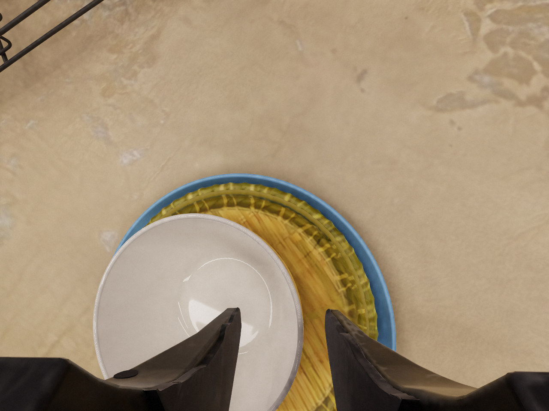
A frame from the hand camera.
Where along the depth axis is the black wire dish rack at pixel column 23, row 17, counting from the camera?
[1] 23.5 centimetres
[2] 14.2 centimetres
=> [1]
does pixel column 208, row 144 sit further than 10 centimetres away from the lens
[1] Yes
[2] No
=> [1]
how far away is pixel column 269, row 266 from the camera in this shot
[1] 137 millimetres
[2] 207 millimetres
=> [2]
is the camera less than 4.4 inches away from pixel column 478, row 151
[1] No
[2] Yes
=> [1]
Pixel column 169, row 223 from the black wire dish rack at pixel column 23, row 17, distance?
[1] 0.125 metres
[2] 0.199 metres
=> [2]
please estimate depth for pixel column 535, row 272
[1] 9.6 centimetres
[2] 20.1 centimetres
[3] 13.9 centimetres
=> [2]
